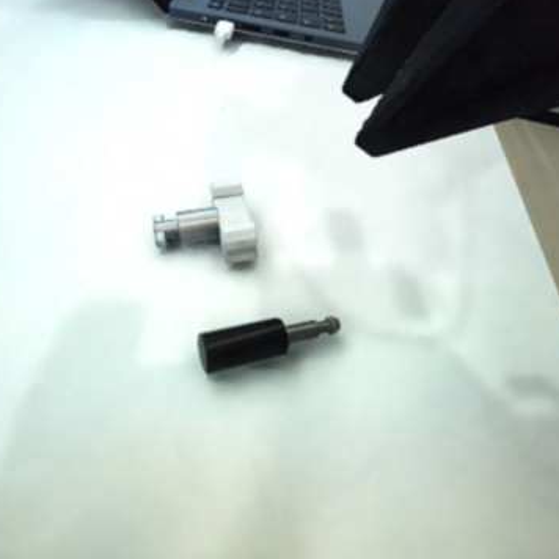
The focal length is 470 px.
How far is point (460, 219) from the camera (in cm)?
22.5
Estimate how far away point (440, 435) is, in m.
0.141
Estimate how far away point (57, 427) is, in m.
0.124
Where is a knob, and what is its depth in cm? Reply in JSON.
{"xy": [244, 242], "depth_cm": 16.8}
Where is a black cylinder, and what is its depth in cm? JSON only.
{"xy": [258, 341], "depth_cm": 14.1}
